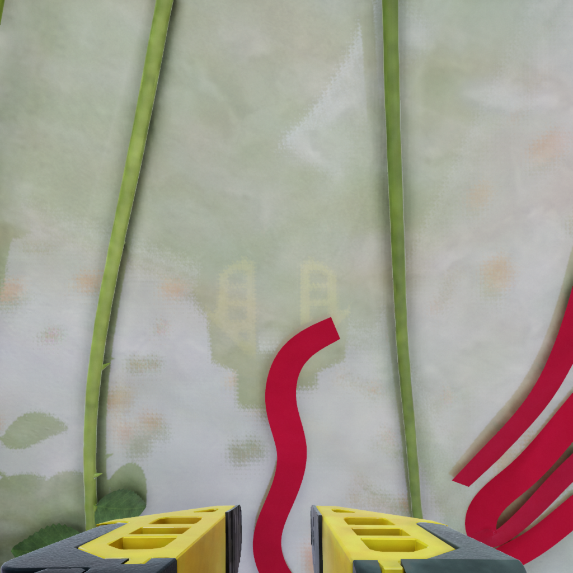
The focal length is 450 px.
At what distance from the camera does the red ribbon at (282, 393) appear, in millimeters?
Roughly 168 mm.
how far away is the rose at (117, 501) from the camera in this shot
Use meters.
Roughly 0.176 m.
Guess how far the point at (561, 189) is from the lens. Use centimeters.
Roughly 14.9 cm.
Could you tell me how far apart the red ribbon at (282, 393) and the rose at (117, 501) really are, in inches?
Roughly 3.1 in.
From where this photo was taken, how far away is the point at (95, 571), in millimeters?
Roughly 62 mm.
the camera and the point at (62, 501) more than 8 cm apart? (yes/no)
Yes.
